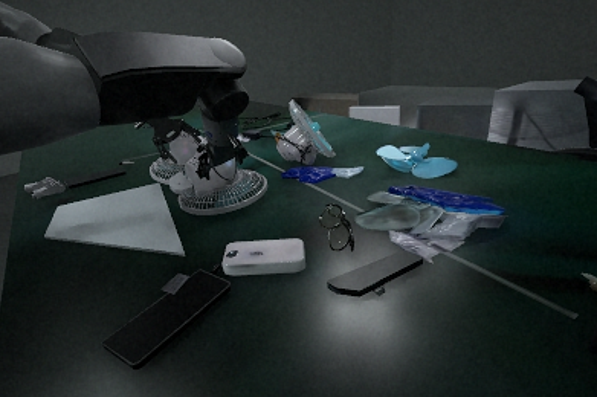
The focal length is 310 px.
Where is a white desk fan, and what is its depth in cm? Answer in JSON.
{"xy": [295, 141], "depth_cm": 94.2}
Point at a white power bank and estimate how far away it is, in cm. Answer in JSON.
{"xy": [287, 257], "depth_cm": 49.9}
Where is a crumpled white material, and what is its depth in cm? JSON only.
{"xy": [426, 249], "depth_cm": 51.3}
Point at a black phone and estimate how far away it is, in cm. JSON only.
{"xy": [167, 321], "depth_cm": 41.7}
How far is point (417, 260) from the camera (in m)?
0.48
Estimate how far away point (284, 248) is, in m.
0.52
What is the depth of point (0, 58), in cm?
23.6
